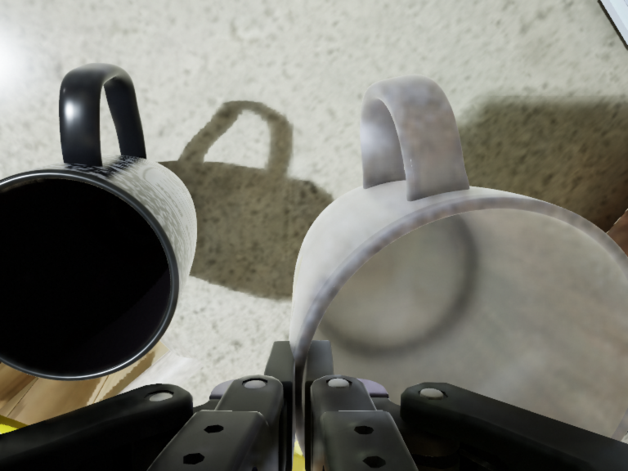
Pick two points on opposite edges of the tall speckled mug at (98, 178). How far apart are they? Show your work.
Actual size ≈ 12.7 cm
Endpoints: (98, 63), (98, 377)
Apparent size = 377 − 63 = 314 px
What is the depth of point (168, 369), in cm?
37.3
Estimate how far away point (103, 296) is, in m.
0.27
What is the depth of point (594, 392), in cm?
15.9
